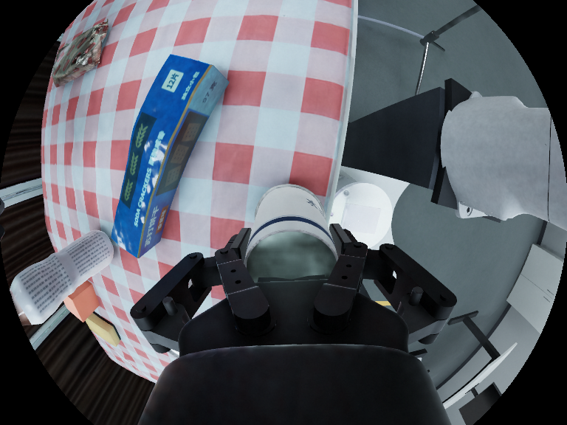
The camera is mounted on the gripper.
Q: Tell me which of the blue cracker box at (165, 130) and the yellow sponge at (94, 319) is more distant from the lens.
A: The yellow sponge.
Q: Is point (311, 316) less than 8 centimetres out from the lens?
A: Yep.
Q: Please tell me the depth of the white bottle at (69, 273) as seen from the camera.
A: Around 12.9 centimetres.
